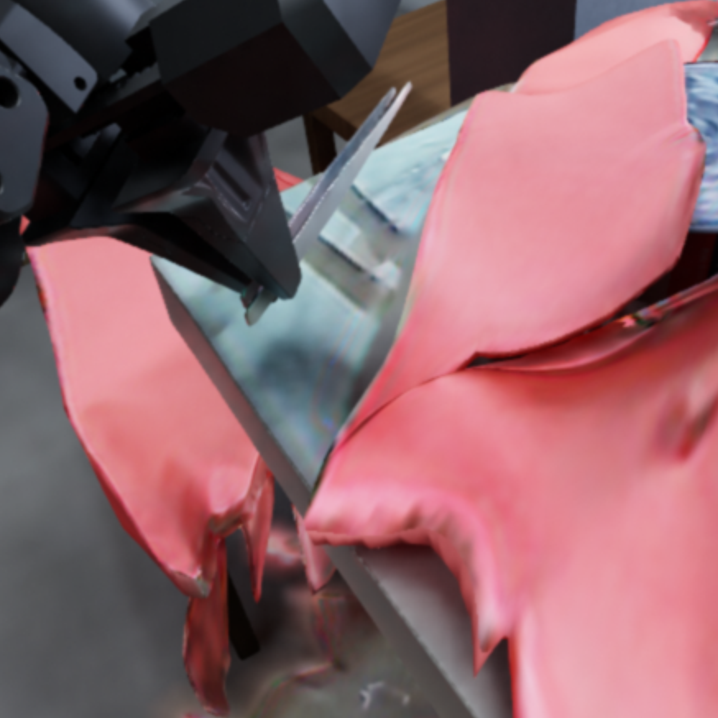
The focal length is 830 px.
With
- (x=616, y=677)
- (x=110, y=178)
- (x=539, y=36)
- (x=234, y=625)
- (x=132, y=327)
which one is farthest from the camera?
(x=234, y=625)

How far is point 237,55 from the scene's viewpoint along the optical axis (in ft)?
0.504

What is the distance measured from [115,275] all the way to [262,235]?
1.498 feet

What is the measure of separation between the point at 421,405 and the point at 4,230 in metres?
0.112

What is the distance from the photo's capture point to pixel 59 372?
0.647 metres

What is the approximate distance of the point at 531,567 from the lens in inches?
7.41

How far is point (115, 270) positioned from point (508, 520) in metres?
0.542

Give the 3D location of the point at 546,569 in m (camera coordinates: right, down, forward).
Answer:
(0.041, 0.047, 0.188)

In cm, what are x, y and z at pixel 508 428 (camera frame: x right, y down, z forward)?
(3.7, 1.7, 21.1)

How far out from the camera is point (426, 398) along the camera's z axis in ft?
0.729

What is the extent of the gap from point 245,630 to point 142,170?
0.833m

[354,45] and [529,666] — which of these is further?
[529,666]

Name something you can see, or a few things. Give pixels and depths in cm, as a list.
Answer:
- long metal tweezers (342, 166): 30.7 cm

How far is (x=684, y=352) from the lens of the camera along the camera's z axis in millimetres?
208

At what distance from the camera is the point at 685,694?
0.169 metres

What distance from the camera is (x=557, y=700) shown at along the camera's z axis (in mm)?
175

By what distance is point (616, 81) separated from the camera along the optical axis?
30.5 centimetres

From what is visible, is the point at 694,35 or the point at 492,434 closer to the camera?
the point at 492,434
